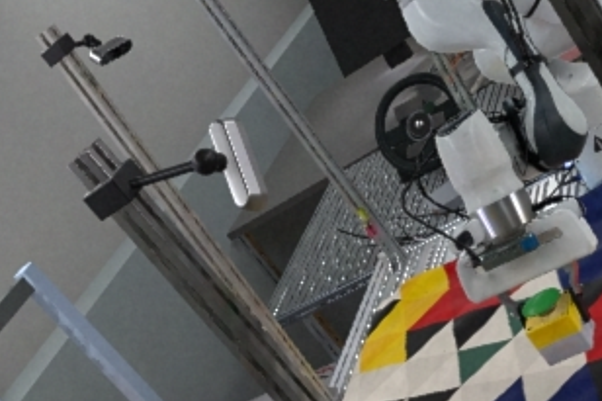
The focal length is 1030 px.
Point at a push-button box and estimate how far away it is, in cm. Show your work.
Position in the image: (558, 317)
Edge pixels: (532, 295), (579, 353)
Apparent span = √((579 - 532)² + (353 - 295)²) = 75 px
True span ≈ 10.6 cm
Distance = focal length × true span / apparent span = 1030 × 10.6 / 75 = 145.6 cm
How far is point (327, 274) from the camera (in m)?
2.763
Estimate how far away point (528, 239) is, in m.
1.403
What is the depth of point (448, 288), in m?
2.081
